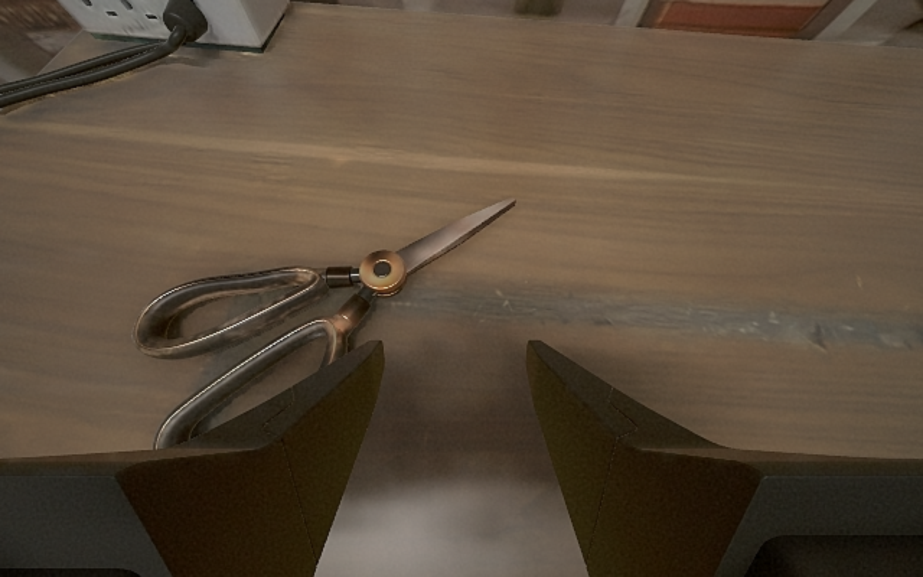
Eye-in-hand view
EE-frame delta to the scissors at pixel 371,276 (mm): left: 43, up: 10, forward: 54
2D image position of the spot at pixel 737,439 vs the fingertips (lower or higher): lower
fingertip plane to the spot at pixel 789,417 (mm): 21
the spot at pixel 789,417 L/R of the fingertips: right
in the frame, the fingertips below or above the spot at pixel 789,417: above
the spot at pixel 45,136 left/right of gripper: left
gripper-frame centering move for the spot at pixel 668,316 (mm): right: 112, down: 12
